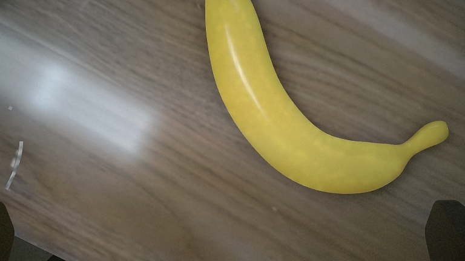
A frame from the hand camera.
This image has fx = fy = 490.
**Is the pointing axis of your fingers within 0.04 m of the yellow banana at x=278, y=144? (yes/no)**
No.

**How far laterally do the gripper fingers have to travel to be aligned with the spot at x=92, y=131? Report lengths in metres.**
left: 0.081

**What's the approach-axis offset to the yellow banana at x=278, y=144 from the fingertips? Report lengths in metres.**
0.140

**Check whether the spot at x=359, y=90 sits less than 0.35 m away from the jaw tips. (yes/no)**
Yes.

**What's the approach-axis offset to the spot at x=10, y=127 from the fingertips? Report lengths in metres.**
0.161

**Could you tell me how far to the left or right the spot at x=10, y=127 is from the fingers? Report lengths in metres.**
left: 0.128

**What distance is the spot at x=92, y=131 from the camera at? Report lengths in metres.**
0.292

